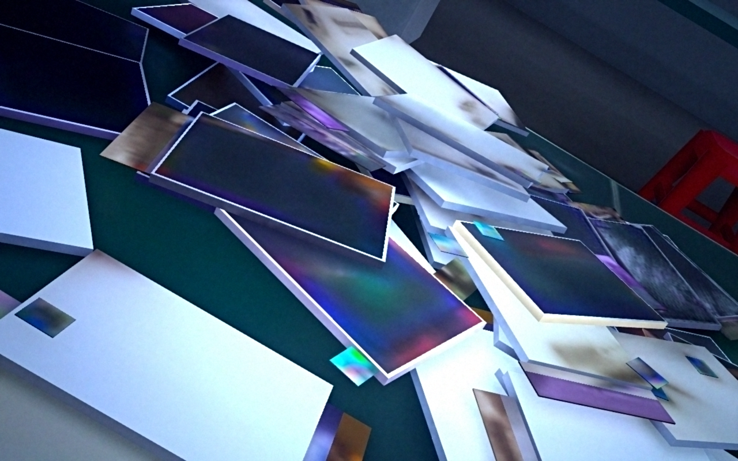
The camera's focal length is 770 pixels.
**Question:** which one is more distant point column 55, row 361 or the display panel located at column 555, row 354
**Answer:** the display panel located at column 555, row 354

**Question:** I'd like the distance from the camera to the white panel located at column 197, row 412.
**Answer:** 14.9 cm

**Question:** How far back from the lens is the dark panel located at column 342, row 194?
**Answer:** 22.2 cm

**Question:** Distance of point column 263, row 405 from the lens?
**Answer:** 16.0 cm

**Question:** Check the photo: how much farther is point column 490, row 211 than point column 245, row 301?
**Answer:** 6.2 cm

